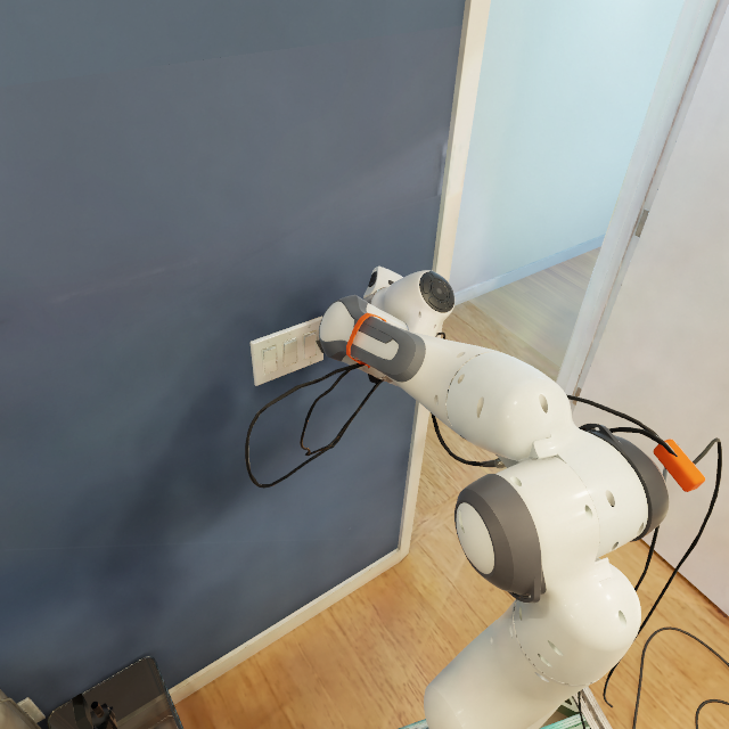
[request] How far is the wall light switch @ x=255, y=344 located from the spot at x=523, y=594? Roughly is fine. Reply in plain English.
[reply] A string stretched from the wall light switch @ x=255, y=344 to the spot at x=523, y=594 would measure 73 centimetres.
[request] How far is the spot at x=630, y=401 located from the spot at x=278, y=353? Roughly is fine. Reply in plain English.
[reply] A string stretched from the spot at x=630, y=401 to the spot at x=278, y=353 would measure 139 centimetres.
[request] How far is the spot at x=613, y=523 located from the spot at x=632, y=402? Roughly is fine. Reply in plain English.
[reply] A string stretched from the spot at x=613, y=523 to the spot at x=632, y=402 would measure 162 centimetres.
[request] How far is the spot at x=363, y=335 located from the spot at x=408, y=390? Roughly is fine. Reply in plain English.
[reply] A string stretched from the spot at x=363, y=335 to the spot at x=408, y=390 would measure 11 centimetres.
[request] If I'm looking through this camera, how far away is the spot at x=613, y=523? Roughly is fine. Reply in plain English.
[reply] In this image, the depth of the spot at x=613, y=523 is roughly 55 centimetres.
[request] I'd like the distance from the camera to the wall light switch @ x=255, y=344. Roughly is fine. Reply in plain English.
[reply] Seen from the camera, the wall light switch @ x=255, y=344 lies at a depth of 113 centimetres.
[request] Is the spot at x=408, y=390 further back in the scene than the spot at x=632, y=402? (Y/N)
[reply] N
